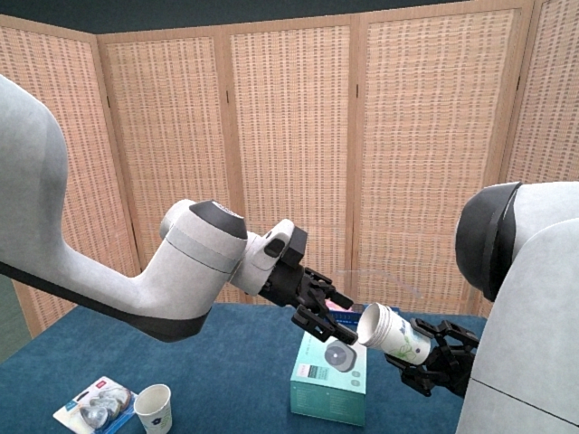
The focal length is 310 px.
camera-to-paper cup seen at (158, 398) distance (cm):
69
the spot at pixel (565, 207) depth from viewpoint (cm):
22
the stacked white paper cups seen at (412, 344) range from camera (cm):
48
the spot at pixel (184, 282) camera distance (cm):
36
